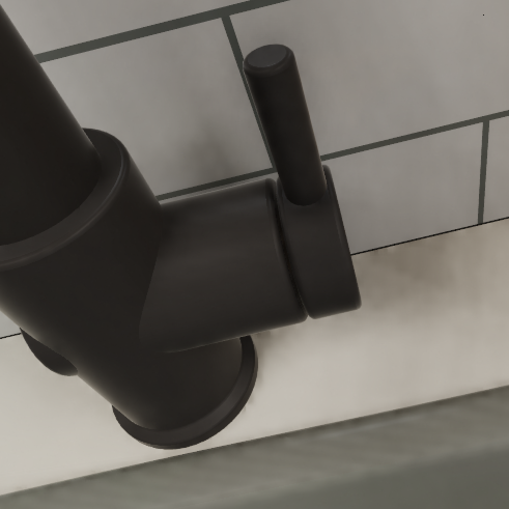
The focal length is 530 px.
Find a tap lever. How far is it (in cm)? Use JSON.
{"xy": [275, 89], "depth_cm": 7.3}
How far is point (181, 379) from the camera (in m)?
0.11
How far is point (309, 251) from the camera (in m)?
0.09
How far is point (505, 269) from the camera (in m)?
0.14
